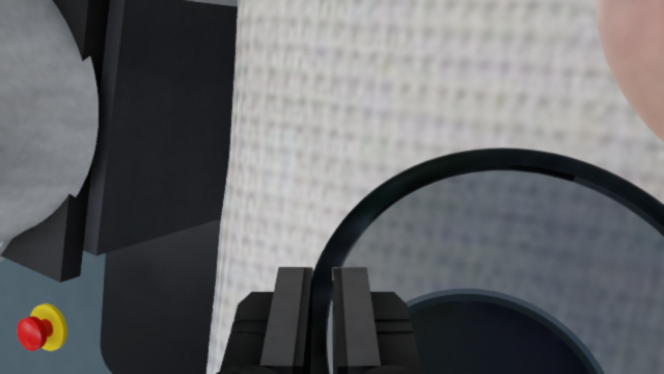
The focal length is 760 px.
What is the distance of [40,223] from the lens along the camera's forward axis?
0.407m

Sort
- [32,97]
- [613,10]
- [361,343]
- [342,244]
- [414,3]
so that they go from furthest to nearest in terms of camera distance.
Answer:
[32,97]
[414,3]
[342,244]
[361,343]
[613,10]

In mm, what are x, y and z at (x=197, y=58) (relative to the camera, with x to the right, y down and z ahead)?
(-78, -75, 442)

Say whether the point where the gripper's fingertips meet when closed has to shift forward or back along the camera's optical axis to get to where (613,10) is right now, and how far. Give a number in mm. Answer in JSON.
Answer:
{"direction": "back", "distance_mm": 46}

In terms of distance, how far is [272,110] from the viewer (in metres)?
0.345

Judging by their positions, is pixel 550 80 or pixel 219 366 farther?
pixel 219 366

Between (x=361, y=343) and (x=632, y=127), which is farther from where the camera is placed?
(x=632, y=127)

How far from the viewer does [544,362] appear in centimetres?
23.3

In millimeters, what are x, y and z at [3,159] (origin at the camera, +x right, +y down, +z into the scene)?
(-153, -13, 352)

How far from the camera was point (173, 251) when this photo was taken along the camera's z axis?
3.642 ft

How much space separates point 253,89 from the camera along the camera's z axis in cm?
34.8

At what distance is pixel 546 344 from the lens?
23.6 centimetres

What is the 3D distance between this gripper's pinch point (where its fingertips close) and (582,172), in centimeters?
6.5

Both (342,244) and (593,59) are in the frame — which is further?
(593,59)

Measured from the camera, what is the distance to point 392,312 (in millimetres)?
139

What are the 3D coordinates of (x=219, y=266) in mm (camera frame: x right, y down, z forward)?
(-56, 40, 378)

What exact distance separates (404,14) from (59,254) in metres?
0.224

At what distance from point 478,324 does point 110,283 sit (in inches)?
40.22

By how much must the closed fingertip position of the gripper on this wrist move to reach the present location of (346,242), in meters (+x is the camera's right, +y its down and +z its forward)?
(0.005, -0.016, 0.007)

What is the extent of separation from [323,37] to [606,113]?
12.1cm

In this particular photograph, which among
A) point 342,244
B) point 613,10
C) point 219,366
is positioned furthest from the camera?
point 219,366

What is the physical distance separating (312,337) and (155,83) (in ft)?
0.979

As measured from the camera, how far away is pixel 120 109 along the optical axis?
39.6 cm

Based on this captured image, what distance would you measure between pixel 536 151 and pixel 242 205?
21.4 cm

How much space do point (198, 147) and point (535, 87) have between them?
0.239 m

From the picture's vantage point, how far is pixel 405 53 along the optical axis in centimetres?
31.2

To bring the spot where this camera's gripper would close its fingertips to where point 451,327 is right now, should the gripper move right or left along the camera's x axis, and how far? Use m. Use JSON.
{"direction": "right", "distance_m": 0.039}
